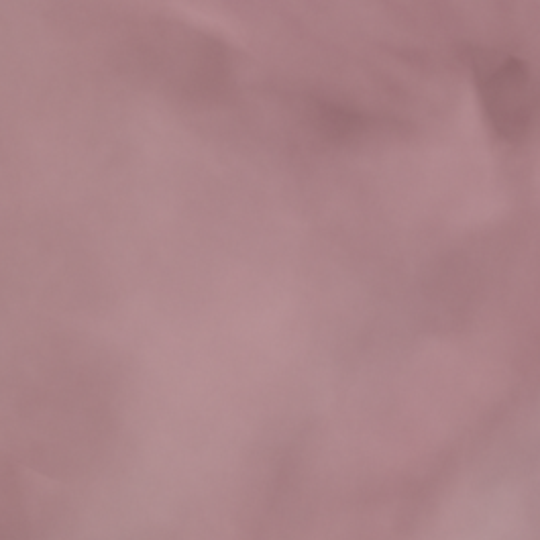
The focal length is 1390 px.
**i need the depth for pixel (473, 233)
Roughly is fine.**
~0.27 m

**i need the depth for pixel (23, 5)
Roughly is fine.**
~0.25 m

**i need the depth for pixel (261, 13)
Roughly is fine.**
~0.27 m

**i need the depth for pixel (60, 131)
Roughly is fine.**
~0.24 m

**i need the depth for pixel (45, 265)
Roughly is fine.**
~0.23 m

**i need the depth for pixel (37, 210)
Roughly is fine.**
~0.23 m

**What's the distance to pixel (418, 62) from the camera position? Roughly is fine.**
~0.28 m

